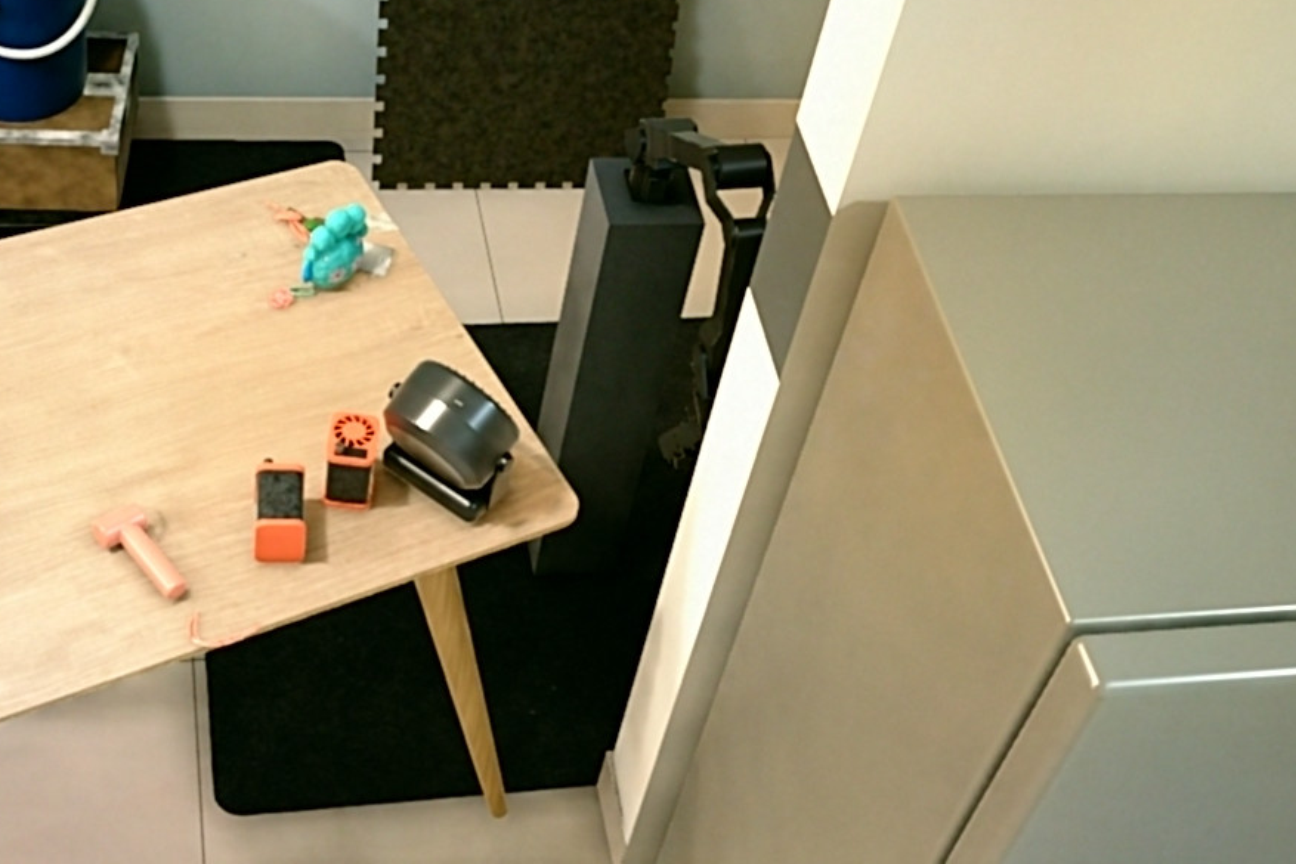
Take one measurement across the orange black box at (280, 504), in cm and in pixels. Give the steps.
Actual span ≈ 11.5 cm
Edges: (280, 464), (280, 562)
Span in the image = 562 − 464 = 98 px
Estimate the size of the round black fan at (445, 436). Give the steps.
Actual span ≈ 17.8 cm
Edges: (388, 397), (509, 479)
Span in the image = √((509 − 388)² + (479 − 397)²) = 146 px
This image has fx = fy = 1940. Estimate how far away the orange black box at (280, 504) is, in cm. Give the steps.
Distance from the camera = focal length × actual span / span in the image = 1940 × 11.5 / 98 = 227.7 cm
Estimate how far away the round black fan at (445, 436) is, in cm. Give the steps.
Distance from the camera = focal length × actual span / span in the image = 1940 × 17.8 / 146 = 236.5 cm
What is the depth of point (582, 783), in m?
3.008
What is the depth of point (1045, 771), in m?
1.613
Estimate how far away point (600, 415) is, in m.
2.982
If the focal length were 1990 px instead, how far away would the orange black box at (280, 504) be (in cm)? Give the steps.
Distance from the camera = focal length × actual span / span in the image = 1990 × 11.5 / 98 = 233.5 cm
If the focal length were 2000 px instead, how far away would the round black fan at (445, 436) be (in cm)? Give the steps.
Distance from the camera = focal length × actual span / span in the image = 2000 × 17.8 / 146 = 243.8 cm
